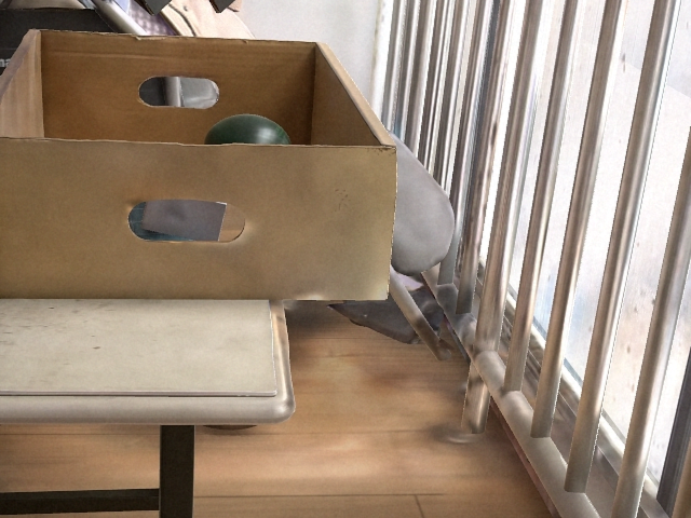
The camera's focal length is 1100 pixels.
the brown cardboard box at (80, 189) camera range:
68.7 centimeters
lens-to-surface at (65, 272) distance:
70.8 centimeters
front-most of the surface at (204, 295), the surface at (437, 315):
the surface at (204, 295)
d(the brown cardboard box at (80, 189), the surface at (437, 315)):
90.4 centimeters
